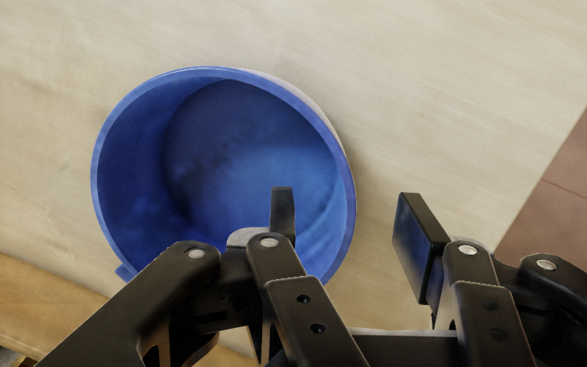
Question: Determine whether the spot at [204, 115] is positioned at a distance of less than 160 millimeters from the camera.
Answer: No.

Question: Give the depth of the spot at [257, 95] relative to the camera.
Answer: I'd estimate 221 millimeters.

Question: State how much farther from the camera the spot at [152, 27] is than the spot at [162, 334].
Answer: About 120 millimeters further away.

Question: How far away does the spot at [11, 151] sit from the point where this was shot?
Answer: Somewhere near 256 millimeters.

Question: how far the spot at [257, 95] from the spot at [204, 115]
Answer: Just about 28 millimeters.

